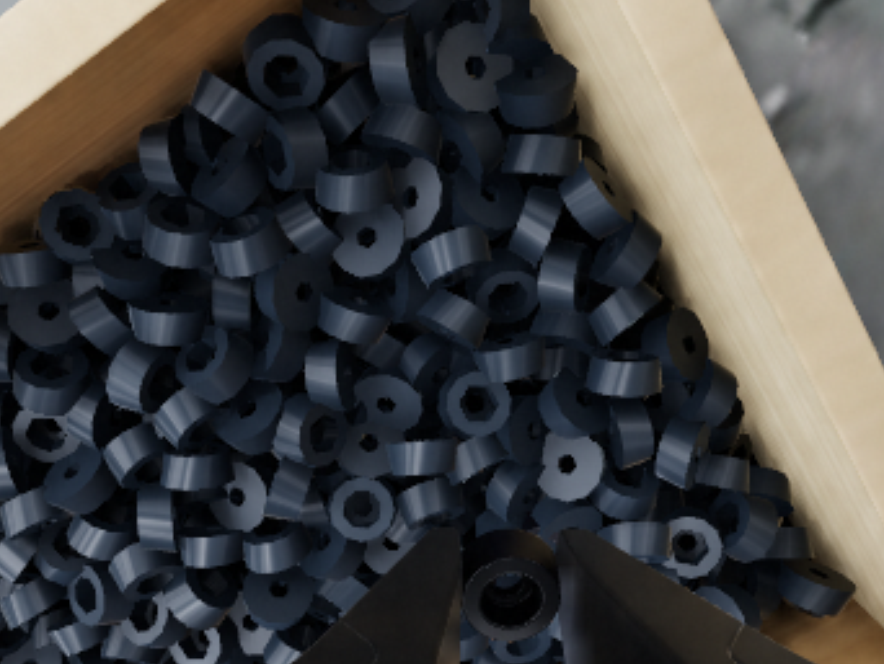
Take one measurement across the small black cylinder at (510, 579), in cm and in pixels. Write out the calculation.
True size ~ 1.6 cm
Edges: (510, 530), (510, 643)
Size in pixels = 643 - 530 = 113 px
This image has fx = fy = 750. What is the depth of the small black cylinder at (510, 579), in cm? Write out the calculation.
Distance = focal length * true size / size in pixels = 750 * 1.6 / 113 = 10.6 cm
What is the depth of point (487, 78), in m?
0.137
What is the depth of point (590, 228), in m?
0.144
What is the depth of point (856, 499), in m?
0.130
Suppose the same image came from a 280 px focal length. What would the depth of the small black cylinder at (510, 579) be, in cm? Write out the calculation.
Distance = focal length * true size / size in pixels = 280 * 1.6 / 113 = 4.0 cm
